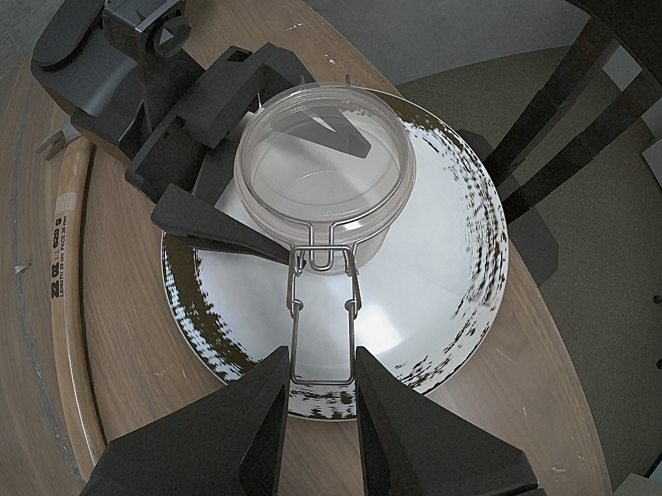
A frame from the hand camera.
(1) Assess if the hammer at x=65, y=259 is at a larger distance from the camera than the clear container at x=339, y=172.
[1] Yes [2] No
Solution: 1
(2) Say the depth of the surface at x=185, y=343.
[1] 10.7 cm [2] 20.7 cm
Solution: 2
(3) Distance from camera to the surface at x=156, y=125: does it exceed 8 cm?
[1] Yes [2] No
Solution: 1
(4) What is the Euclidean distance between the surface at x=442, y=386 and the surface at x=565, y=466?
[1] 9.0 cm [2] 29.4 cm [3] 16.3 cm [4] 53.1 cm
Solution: 3
